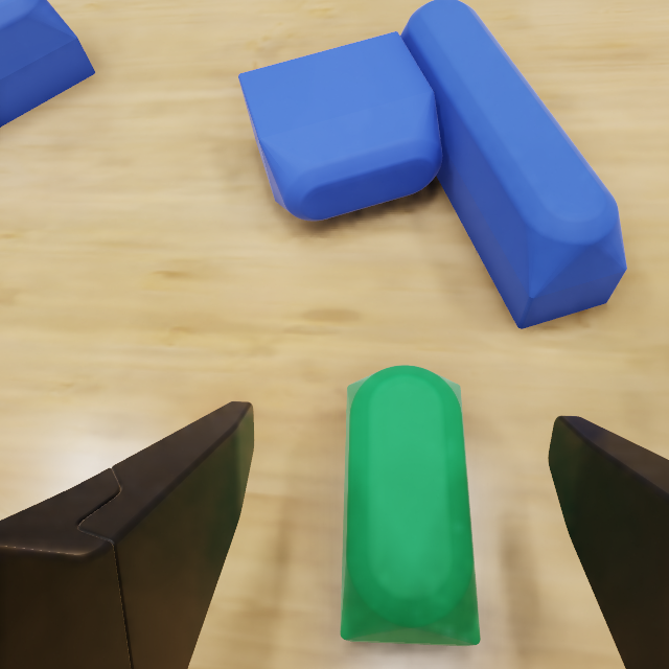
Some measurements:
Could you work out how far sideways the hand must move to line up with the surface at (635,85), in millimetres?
105 millimetres to the right.
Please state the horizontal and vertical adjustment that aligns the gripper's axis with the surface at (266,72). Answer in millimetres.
45 millimetres to the left, then 74 millimetres up.
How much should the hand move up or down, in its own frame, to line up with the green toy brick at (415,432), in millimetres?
10 millimetres down.
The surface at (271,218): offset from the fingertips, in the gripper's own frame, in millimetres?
43 millimetres to the left, then 21 millimetres up, then 123 millimetres forward.
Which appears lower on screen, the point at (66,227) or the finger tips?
The finger tips.
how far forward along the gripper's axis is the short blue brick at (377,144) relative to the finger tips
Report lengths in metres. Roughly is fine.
Approximately 0.11 metres.
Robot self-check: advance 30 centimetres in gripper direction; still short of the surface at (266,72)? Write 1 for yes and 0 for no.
0
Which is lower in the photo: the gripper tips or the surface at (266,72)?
The gripper tips.
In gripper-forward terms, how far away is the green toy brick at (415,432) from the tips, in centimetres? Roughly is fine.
Approximately 2 centimetres.
